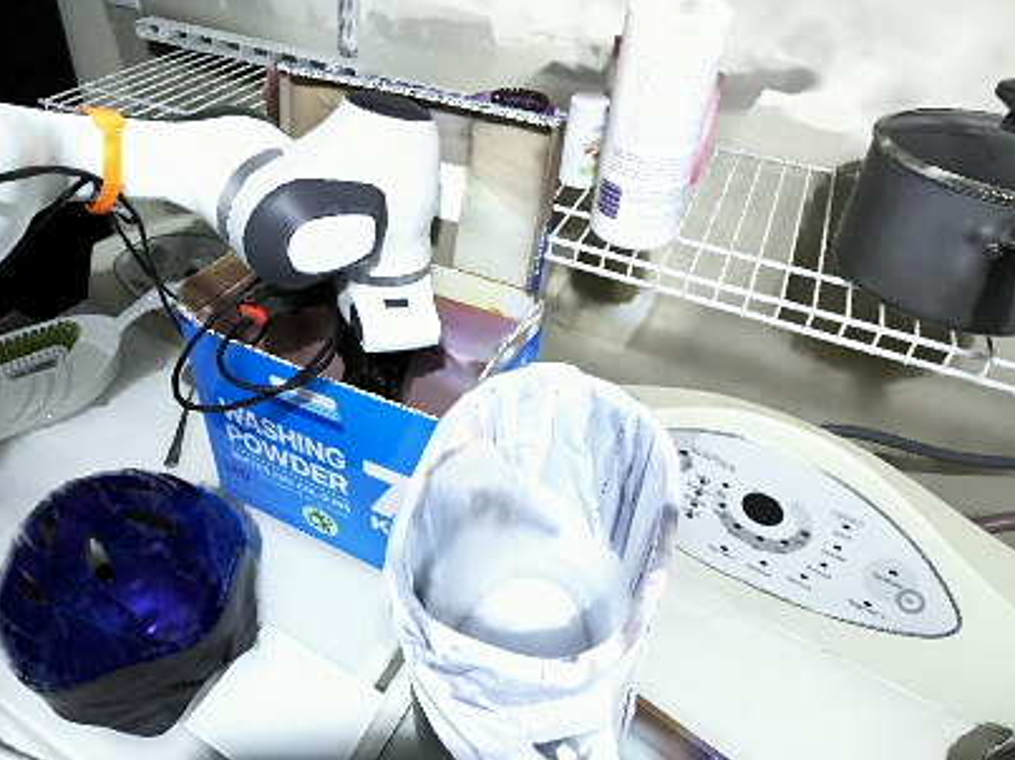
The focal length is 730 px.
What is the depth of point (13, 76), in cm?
206.5
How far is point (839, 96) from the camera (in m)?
0.796
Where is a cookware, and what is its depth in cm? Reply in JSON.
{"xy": [1001, 159], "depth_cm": 52.8}
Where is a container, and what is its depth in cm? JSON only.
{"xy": [462, 577], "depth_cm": 61.7}
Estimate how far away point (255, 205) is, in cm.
49.6
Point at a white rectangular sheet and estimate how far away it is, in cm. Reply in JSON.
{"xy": [288, 731], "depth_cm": 61.8}
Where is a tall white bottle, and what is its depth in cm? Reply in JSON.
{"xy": [666, 139], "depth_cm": 59.6}
